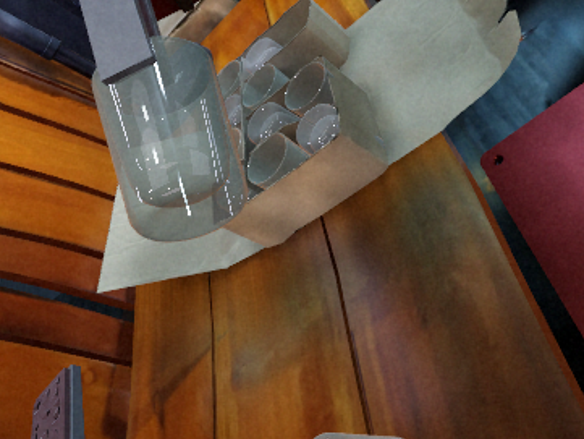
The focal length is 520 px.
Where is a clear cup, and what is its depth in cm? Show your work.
Pixel: (181, 133)
Edge pixels: (149, 64), (197, 237)
Apparent size = √((197 − 149)² + (237 − 64)²) = 180 px
Real size ≈ 6.6 cm
Depth = focal length × real size ÷ apparent size = 520 × 6.6 ÷ 180 = 19.1 cm
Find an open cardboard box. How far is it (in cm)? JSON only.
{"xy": [410, 88], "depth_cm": 45.9}
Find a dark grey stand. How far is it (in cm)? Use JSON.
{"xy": [46, 51], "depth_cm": 72.0}
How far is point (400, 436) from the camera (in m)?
0.322
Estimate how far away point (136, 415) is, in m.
0.515
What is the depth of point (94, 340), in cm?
55.5
